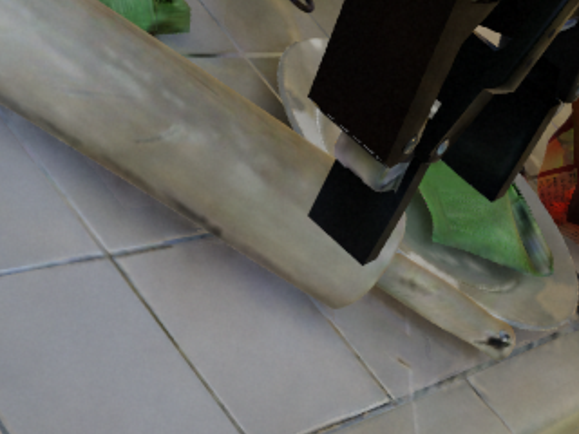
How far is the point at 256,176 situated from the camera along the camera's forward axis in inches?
26.66

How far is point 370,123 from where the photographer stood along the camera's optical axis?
369mm

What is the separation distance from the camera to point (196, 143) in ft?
2.19

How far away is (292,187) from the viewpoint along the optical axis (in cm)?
68.4

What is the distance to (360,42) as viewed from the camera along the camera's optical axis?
14.20 inches

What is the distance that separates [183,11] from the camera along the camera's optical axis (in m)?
0.82

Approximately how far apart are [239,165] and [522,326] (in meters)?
0.20

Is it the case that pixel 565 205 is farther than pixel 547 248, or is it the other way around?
pixel 565 205

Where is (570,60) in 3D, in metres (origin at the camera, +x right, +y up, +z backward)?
(0.077, 0.043, -0.431)

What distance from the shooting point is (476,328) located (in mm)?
744

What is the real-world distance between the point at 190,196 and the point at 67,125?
0.06 meters

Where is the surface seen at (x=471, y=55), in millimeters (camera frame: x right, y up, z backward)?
(44, 39, -383)

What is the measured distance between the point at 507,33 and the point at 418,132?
0.04 metres

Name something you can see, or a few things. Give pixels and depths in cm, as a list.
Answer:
- wooden rolling pin (169, 107): 66.2 cm

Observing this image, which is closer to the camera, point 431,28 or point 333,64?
point 431,28

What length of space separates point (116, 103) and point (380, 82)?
30.7 centimetres

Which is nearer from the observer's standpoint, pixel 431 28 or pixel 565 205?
pixel 431 28

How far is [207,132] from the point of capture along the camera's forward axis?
66.8cm
